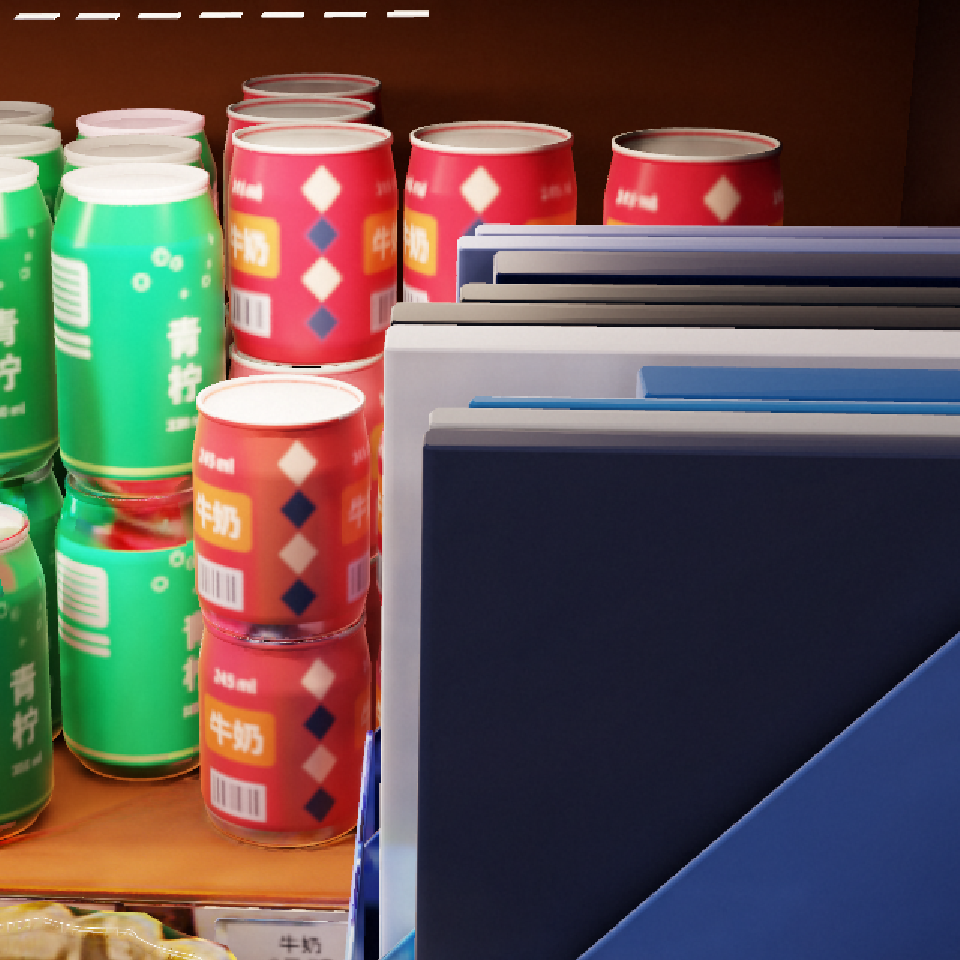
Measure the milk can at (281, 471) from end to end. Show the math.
True size ≈ 10.4 cm
Edge pixels: (281, 373), (281, 640)
Size in the image = 640 − 373 = 267 px
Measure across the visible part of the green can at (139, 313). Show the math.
True size ≈ 13.2 cm
Edge pixels: (134, 163), (147, 497)
Size in the image = √((147 − 134)² + (497 − 163)²) = 334 px
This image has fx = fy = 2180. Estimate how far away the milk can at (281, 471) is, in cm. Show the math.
Depth = focal length × true size / size in the image = 2180 × 10.4 / 267 = 84.9 cm
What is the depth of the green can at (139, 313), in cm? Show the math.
Depth = focal length × true size / size in the image = 2180 × 13.2 / 334 = 86.2 cm
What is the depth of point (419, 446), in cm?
55.0
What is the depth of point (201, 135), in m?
0.950
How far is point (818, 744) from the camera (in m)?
0.479
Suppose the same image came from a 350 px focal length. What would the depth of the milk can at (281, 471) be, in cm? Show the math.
Depth = focal length × true size / size in the image = 350 × 10.4 / 267 = 13.6 cm
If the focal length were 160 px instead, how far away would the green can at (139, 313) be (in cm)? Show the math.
Depth = focal length × true size / size in the image = 160 × 13.2 / 334 = 6.3 cm
